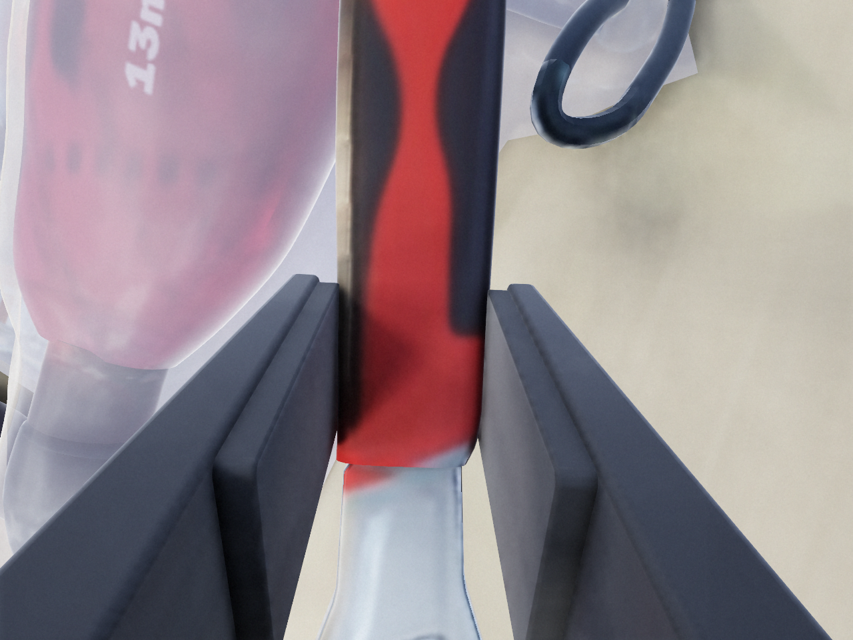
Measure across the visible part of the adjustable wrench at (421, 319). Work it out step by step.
Real size ≈ 2.1 cm
Opposite edges: (338, 317), (485, 322)
Apparent size = √((485 − 338)² + (322 − 317)²) = 147 px
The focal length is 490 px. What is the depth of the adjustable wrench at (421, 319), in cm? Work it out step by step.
Distance from the camera = focal length × real size ÷ apparent size = 490 × 2.1 ÷ 147 = 7.0 cm
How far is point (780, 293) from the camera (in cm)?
14.9
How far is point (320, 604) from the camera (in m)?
0.164
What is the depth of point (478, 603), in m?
0.158
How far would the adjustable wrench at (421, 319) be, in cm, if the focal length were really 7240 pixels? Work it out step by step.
Distance from the camera = focal length × real size ÷ apparent size = 7240 × 2.1 ÷ 147 = 103.4 cm
